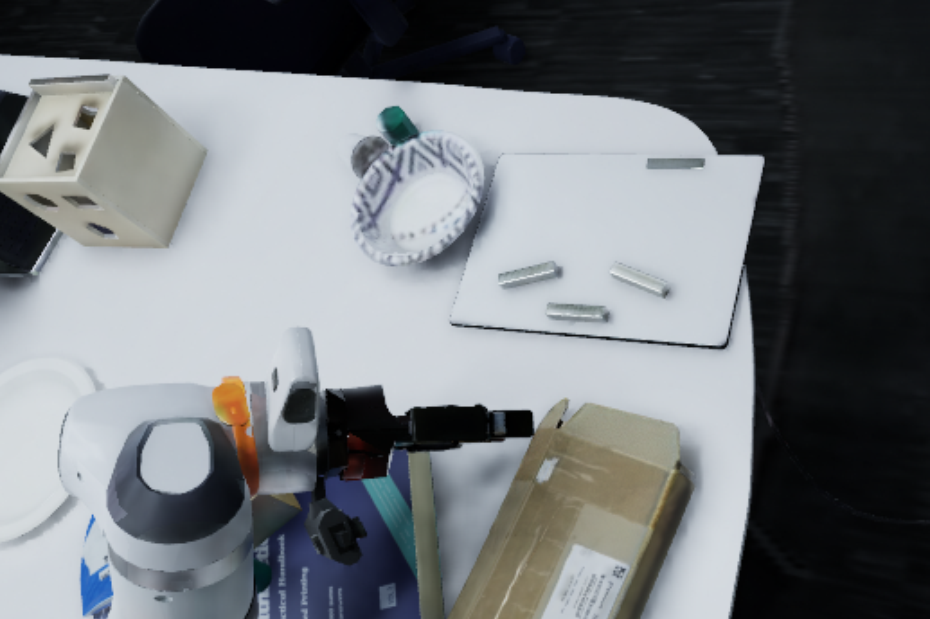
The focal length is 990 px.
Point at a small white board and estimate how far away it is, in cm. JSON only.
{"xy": [567, 209], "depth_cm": 99.9}
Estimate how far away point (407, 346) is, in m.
1.009
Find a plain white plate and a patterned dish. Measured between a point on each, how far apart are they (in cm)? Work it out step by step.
Plain white plate: at (35, 396), depth ≈ 115.7 cm
Patterned dish: at (409, 206), depth ≈ 107.7 cm
Offset across the image ≈ 49.4 cm
Depth offset = 115.7 - 107.7 = 8.0 cm
Distance = sqrt(offset across the image^2 + depth offset^2) = sqrt(49.4^2 + 8.0^2) = 50.0 cm
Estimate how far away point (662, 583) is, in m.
0.828
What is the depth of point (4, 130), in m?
1.359
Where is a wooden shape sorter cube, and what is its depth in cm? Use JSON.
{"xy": [139, 173], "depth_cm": 113.0}
